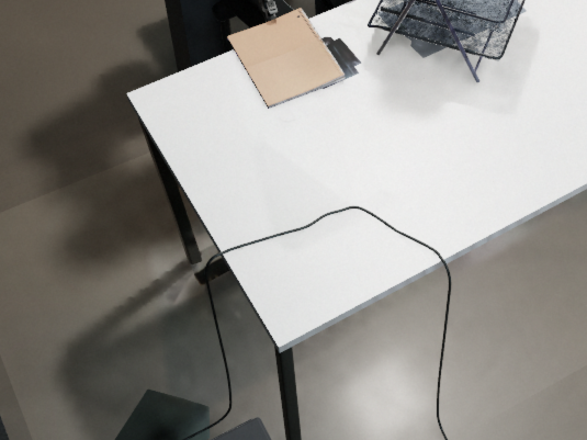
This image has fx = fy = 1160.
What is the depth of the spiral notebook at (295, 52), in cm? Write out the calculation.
Physical span: about 20.4 cm
Endpoints: (247, 72), (324, 42)
Span in pixels = sqrt((324 - 247)^2 + (72 - 42)^2) = 83 px
Distance = focal length * physical span / span in pixels = 1160 * 20.4 / 83 = 285.1 cm
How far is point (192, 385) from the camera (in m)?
3.068
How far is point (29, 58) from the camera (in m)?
3.792
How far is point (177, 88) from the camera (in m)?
2.784
